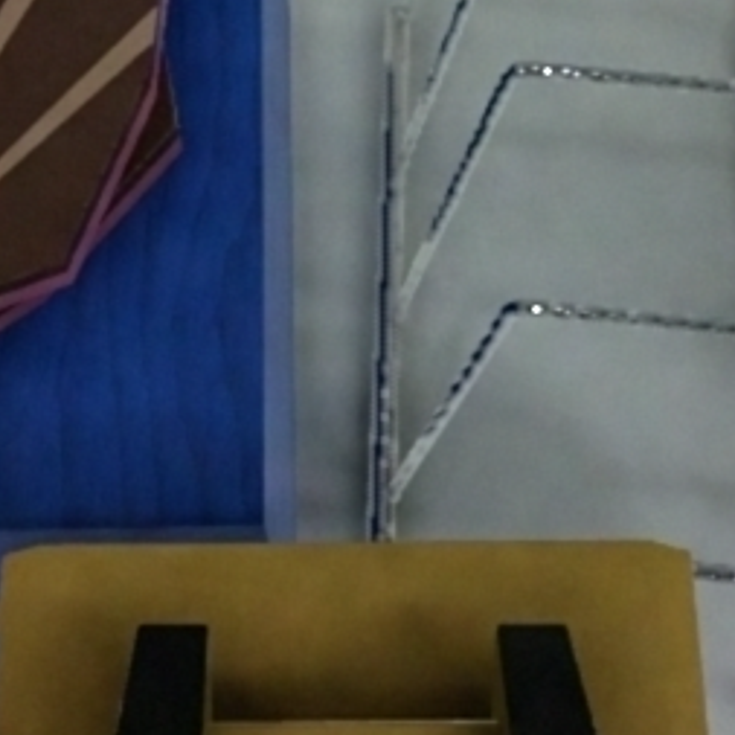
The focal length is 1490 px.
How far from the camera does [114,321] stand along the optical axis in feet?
0.617

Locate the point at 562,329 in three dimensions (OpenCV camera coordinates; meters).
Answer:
(0.040, -0.008, 0.312)

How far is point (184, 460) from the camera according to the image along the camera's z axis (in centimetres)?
18.3

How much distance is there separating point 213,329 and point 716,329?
7.0 centimetres

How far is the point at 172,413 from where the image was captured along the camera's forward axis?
18.4 centimetres

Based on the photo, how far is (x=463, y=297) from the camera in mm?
314

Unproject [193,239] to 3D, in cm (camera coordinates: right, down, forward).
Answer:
(-2.3, -1.6, 19.1)

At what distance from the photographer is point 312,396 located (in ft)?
1.006

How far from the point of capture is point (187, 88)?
198mm

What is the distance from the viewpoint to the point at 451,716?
151 millimetres

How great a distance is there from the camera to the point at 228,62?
7.85 inches

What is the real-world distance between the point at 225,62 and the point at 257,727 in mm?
99

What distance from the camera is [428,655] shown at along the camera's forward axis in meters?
0.152

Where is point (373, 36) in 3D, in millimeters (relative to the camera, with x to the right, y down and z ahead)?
(1, -75, 333)

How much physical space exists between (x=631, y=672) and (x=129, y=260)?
8.1 cm
